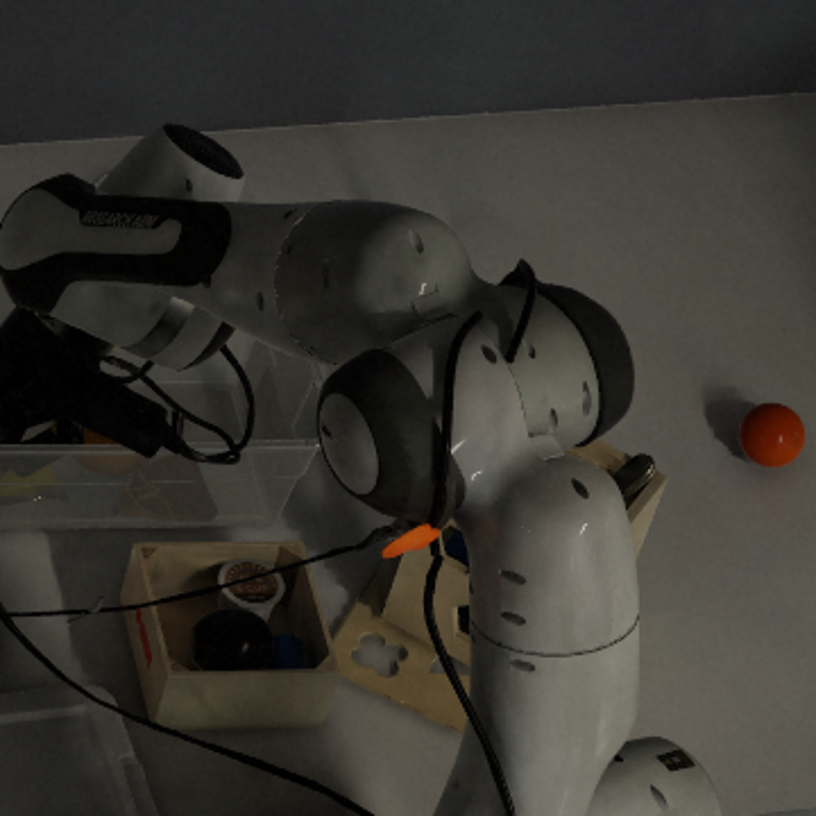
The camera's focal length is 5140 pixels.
Prompt: How far is the orange ball at (771, 431) from where the picture was taken?
a: 670 cm
b: 406 cm
Response: b: 406 cm

Prompt: Check whether the width of the orange ball at (771, 431) is under 4 cm.
a: No
b: Yes
Response: a: No

